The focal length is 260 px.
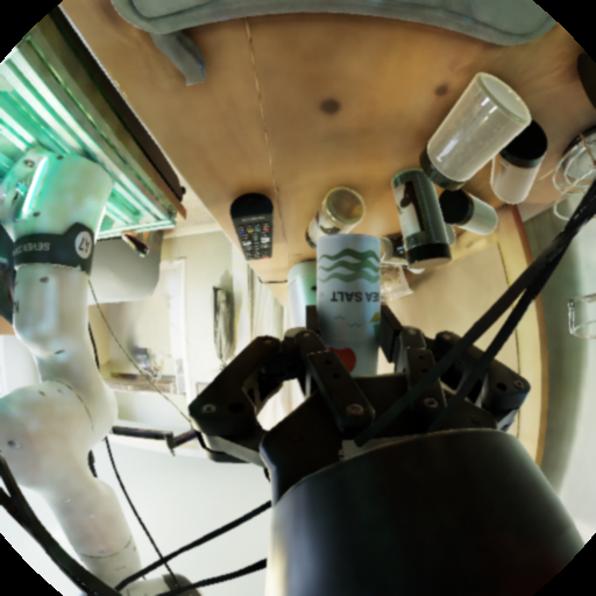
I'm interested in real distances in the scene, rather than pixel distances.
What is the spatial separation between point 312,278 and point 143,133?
0.42 metres

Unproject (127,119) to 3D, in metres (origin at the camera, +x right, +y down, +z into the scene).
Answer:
(-0.261, -0.273, 0.273)

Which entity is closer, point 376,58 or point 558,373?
point 376,58

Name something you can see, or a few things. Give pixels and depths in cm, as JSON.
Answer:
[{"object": "remote control", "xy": [260, 220], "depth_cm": 26.8}, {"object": "cylindrical container", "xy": [449, 148], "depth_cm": 13.5}]

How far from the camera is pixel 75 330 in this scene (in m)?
0.23

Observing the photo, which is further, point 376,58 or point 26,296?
point 26,296

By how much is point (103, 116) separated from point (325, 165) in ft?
0.97

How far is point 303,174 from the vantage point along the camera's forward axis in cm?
22.1

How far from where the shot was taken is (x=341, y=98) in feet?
0.43

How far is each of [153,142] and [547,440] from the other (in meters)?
0.89

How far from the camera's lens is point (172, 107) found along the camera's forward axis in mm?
120

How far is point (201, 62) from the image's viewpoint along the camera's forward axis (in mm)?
88

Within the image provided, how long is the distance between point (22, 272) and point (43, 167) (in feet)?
0.42

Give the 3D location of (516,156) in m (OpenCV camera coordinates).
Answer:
(0.153, -0.099, 0.118)

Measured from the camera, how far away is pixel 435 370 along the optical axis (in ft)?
0.21

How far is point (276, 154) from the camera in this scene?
188 millimetres

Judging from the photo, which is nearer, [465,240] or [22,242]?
[22,242]

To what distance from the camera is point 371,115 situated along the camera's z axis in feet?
0.48
